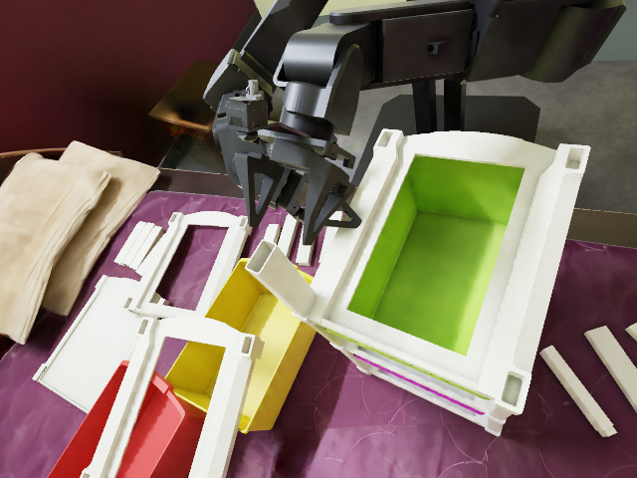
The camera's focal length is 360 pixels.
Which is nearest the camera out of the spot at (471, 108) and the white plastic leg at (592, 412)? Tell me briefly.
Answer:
It's the white plastic leg at (592, 412).
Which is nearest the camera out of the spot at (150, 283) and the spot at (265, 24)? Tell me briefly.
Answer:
It's the spot at (265, 24).
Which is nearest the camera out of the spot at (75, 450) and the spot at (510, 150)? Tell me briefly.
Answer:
It's the spot at (510, 150).
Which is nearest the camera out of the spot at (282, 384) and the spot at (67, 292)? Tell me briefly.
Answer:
It's the spot at (282, 384).
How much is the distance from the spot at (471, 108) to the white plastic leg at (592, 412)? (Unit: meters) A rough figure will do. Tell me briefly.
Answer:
They're about 1.15 m apart.
